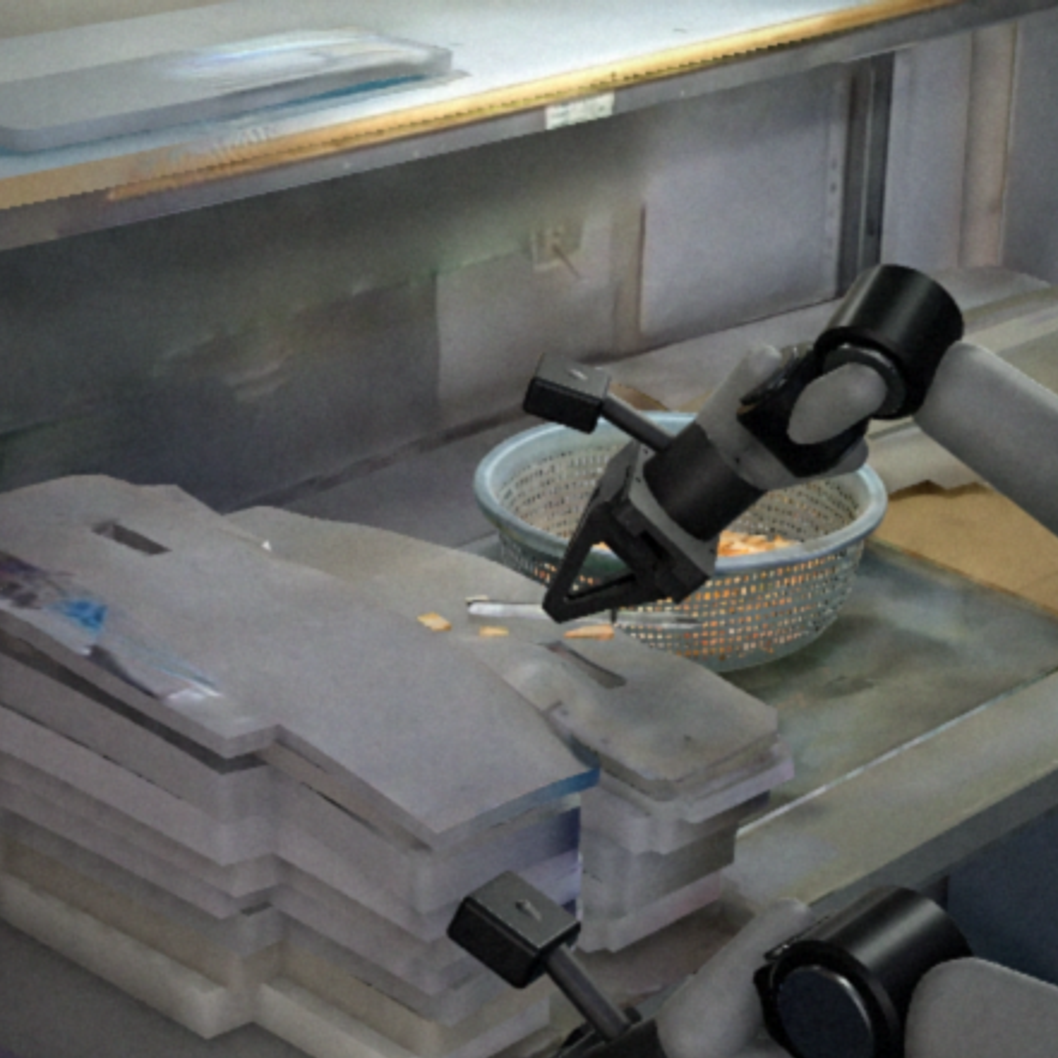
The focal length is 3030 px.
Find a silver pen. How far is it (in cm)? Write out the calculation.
Pixel: (692, 622)
Edges: (590, 615), (704, 622)
Span in pixels = √((704 - 590)² + (622 - 615)²) = 114 px
Actual span ≈ 6.4 cm
Distance = focal length · actual span / span in pixels = 3030 · 6.4 / 114 = 170.1 cm
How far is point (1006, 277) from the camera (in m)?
2.57
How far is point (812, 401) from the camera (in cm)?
156.1
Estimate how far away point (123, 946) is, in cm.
160.2
